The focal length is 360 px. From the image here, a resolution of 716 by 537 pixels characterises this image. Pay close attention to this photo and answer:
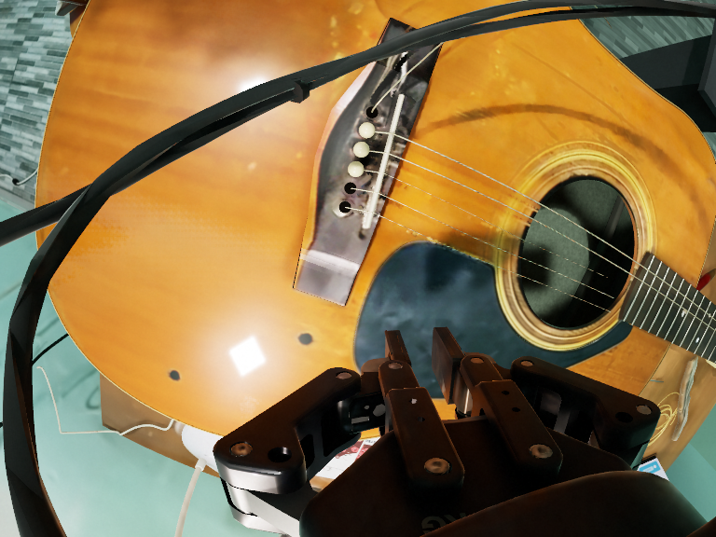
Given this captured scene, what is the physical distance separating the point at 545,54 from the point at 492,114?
0.06 m

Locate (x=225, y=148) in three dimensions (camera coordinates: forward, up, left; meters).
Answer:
(0.177, 0.064, 0.071)

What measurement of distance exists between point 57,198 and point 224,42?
149mm

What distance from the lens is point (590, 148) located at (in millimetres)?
182

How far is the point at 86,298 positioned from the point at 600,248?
44.1 centimetres

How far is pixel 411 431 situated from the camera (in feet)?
0.26

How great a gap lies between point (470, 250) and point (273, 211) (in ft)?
0.36

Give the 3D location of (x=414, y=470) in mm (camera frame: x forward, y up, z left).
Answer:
(67, -43, -12)

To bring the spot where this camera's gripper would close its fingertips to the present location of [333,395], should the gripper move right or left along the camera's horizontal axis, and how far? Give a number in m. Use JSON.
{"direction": "left", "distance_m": 0.035}

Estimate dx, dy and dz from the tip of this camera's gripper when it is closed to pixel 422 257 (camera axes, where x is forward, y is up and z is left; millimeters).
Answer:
(26, 45, -8)

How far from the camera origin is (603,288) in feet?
1.06

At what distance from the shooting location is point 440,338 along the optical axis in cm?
15.3

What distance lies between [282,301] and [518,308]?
14.3cm

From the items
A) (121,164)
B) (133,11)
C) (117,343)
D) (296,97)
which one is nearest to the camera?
(121,164)

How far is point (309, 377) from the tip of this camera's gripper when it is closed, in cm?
7.7

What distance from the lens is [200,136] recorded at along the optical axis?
0.08m

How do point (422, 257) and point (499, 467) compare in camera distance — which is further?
point (422, 257)

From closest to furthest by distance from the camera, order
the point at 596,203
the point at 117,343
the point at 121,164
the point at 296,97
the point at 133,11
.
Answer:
the point at 121,164
the point at 296,97
the point at 133,11
the point at 117,343
the point at 596,203

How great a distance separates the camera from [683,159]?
0.604ft

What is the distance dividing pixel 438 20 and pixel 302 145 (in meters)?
0.10

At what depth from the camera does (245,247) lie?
0.19 metres

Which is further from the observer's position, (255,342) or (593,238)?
(593,238)

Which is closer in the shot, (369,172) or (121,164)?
(121,164)

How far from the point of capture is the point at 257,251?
19.2cm

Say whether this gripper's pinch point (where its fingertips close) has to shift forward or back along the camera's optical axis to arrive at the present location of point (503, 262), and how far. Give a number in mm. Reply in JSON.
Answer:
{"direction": "forward", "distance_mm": 29}

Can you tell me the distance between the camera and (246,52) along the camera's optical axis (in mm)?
163

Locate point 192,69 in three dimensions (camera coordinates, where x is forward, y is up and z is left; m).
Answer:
(0.164, 0.110, 0.092)
